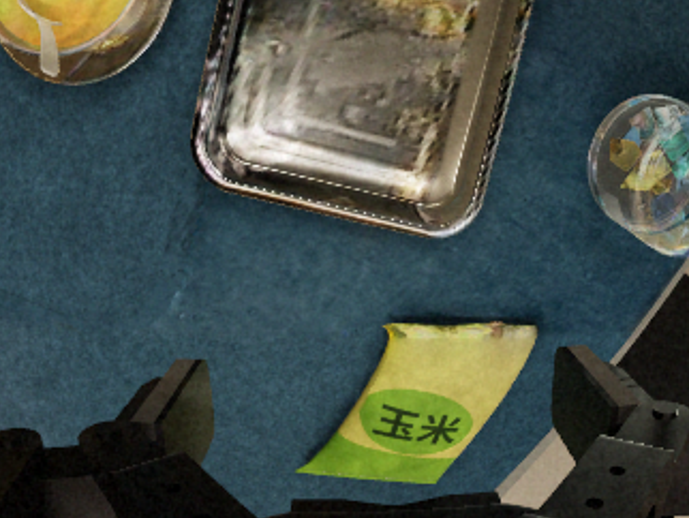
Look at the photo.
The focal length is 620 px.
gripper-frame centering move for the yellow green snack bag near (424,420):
Right by 0.042 metres, down by 0.149 metres.
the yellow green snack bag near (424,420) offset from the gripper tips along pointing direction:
0.260 metres.
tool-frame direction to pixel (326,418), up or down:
Down.
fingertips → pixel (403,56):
0.278 metres.
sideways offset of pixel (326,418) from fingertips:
Left by 0.032 metres.
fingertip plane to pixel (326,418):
0.292 metres.
